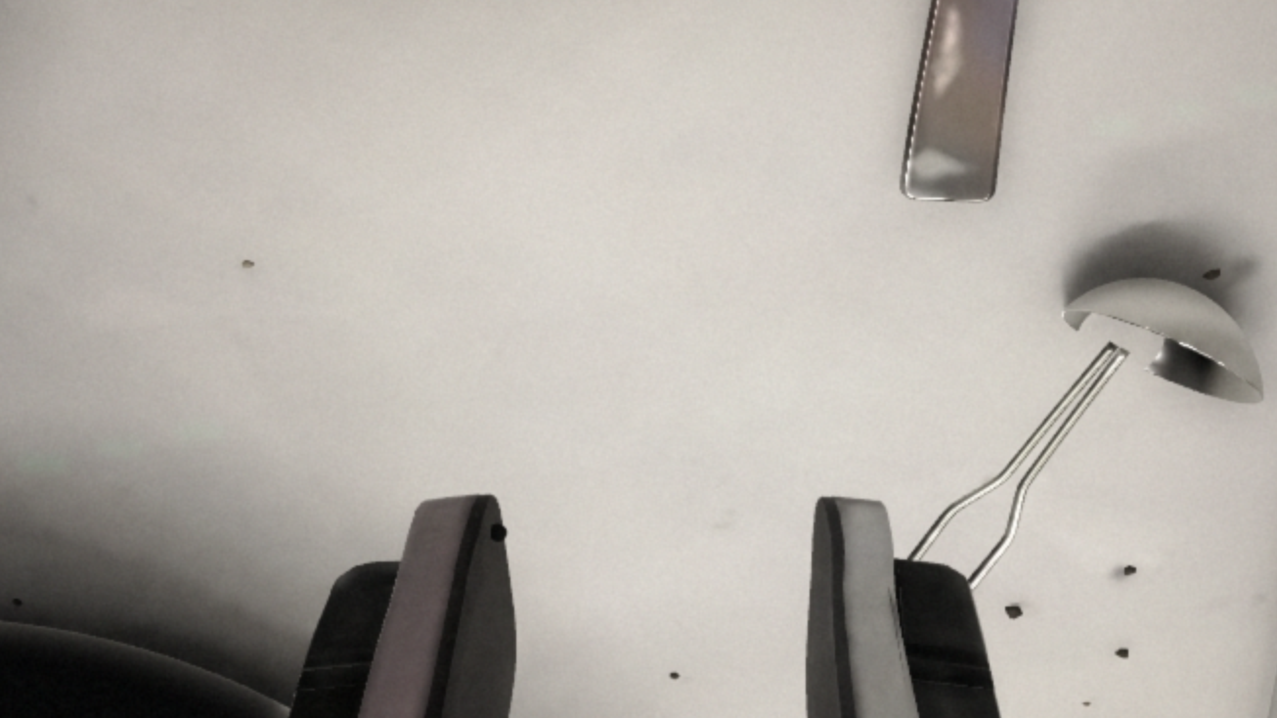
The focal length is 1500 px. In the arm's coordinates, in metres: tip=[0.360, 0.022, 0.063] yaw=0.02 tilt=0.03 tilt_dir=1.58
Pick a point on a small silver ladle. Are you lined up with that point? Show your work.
Small silver ladle: pixel (1223, 362)
Going straight down, the gripper lands at: (693, 32)
Error right in the picture ≈ 0.087 m
Error up in the picture ≈ -0.045 m
Picture right, in the arm's axes = (cos(yaw), sin(yaw)) = (cos(0.02), sin(0.02)) = (1.000, 0.020)
Picture up, in the arm's axes = (-sin(yaw), cos(yaw)) = (-0.020, 1.000)
Move = error right × picture right + error up × picture up = 0.087 × (1.000, 0.020) + (-0.045) × (-0.020, 1.000) = (0.088, -0.043) m
Goal = tip + move = (0.360, 0.022) + (0.088, -0.043) = (0.448, -0.021) m
Length of the move = √(0.088² + (-0.043)²) = 0.098 m
Lined up (within 0.02 m)? 0.098 ≥ 0.02, so no
